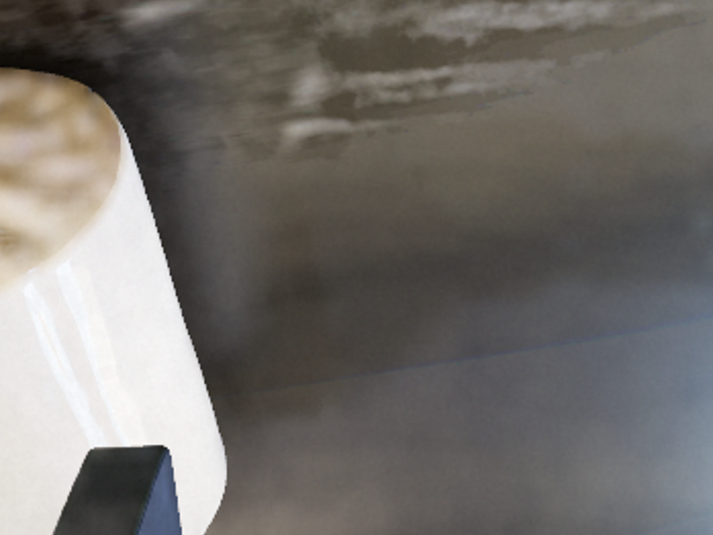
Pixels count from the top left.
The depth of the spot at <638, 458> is 26 cm.
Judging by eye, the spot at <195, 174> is 22 cm from the camera.
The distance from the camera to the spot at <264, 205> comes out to 22 cm.
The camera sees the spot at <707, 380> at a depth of 25 cm.
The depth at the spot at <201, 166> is 21 cm.
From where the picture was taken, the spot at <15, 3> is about 19 cm away.
